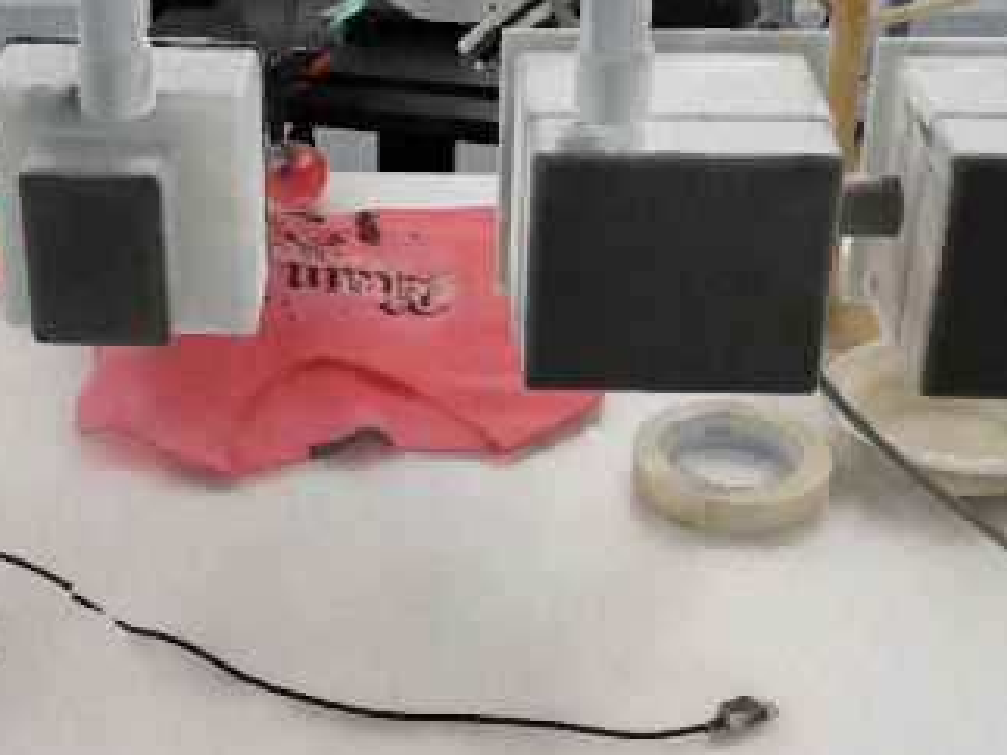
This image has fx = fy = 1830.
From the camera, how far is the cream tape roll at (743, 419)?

approximately 1121 mm

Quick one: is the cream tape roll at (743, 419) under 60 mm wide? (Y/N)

N

